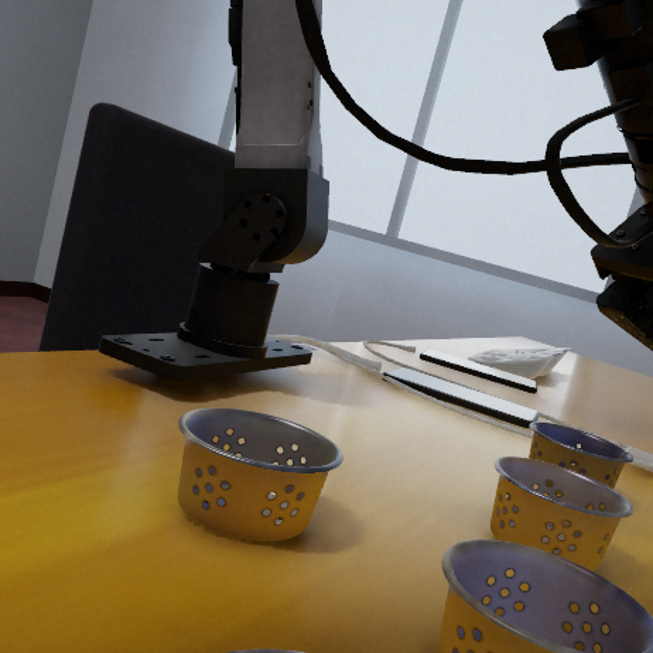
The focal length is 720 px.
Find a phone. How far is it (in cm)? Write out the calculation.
Position in the image: (464, 365)
Edges: (421, 353), (536, 388)
Size in pixels = √((536 - 421)² + (388 - 353)²) = 120 px
True size ≈ 15.5 cm
Depth = focal length · true size / size in pixels = 720 · 15.5 / 120 = 93.0 cm
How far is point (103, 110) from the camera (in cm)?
108.9
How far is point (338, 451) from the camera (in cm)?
32.7
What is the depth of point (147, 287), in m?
1.27
